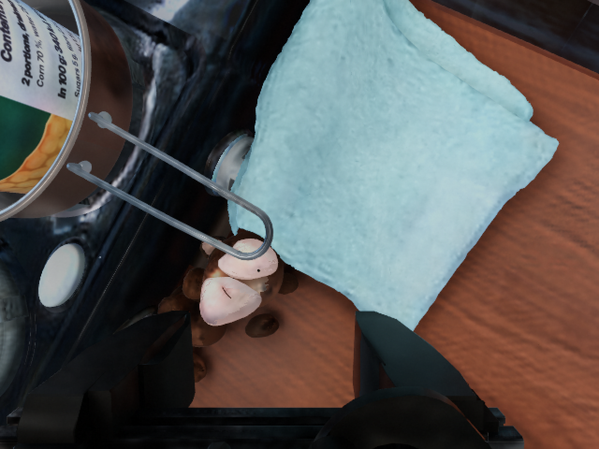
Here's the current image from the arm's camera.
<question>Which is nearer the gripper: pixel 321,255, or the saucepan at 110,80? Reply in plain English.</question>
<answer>The hand is nearer to either pixel 321,255 or the saucepan, and that one is pixel 321,255.</answer>
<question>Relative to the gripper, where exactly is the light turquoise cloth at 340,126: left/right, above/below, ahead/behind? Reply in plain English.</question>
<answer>The fingertips will meet the light turquoise cloth after a gripper-frame move of 2.3 cm right, 7.2 cm up and 4.2 cm forward.</answer>
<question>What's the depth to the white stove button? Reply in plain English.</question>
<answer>The z-distance from the camera to the white stove button is 16.4 cm.</answer>
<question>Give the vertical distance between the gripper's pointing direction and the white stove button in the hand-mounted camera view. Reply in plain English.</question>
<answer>Looking through the wrist camera, the vertical separation between the gripper's forward line and the white stove button is 1.3 cm up.</answer>
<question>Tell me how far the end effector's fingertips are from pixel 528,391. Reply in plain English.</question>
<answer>Pixel 528,391 is located 11.2 cm from the end effector's fingertips.</answer>
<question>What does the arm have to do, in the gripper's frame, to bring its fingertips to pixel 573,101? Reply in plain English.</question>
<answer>From the current fingertip position, pixel 573,101 is reached by moving 11.7 cm right, 8.2 cm up and 4.7 cm forward.</answer>
